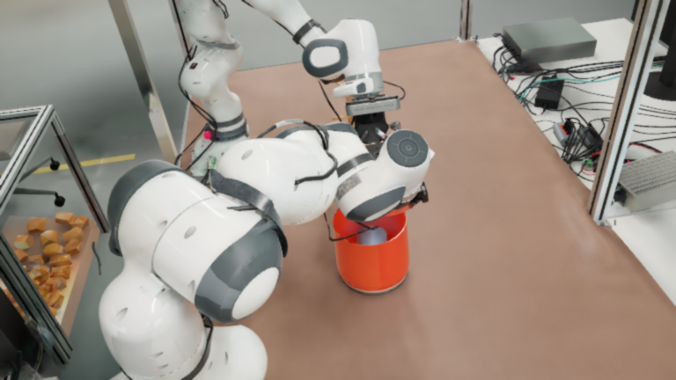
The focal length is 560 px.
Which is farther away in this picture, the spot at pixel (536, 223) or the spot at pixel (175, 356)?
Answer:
spot at pixel (536, 223)
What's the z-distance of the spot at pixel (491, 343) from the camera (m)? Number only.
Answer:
1.26
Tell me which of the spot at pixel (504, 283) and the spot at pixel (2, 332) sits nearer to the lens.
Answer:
spot at pixel (504, 283)
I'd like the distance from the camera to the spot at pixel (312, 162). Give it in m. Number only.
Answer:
0.70
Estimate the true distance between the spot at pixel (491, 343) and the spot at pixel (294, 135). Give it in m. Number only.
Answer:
0.75
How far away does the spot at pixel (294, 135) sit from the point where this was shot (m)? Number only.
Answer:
0.79
